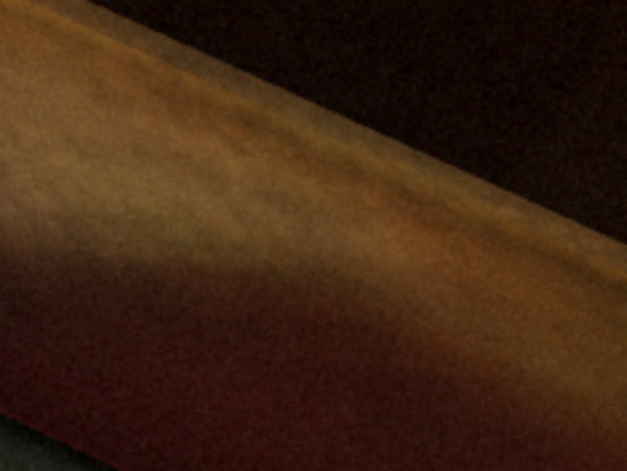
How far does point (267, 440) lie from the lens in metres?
0.942

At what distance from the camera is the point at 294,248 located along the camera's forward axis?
91.1 centimetres

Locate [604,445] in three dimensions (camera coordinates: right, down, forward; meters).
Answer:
(0.037, 0.026, 0.903)

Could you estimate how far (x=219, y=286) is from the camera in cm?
92.5

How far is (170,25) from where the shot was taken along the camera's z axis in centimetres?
101.8

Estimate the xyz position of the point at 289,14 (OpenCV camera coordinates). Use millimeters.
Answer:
(-3, -31, 1020)

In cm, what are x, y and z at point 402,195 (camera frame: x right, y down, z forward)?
(1.1, -0.5, 89.1)

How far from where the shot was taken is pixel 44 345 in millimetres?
955

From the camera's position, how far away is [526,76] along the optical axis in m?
1.013

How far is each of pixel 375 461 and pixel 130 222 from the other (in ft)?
0.147

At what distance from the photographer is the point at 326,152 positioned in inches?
35.19

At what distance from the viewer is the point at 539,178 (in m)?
1.000

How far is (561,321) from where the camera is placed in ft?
2.923
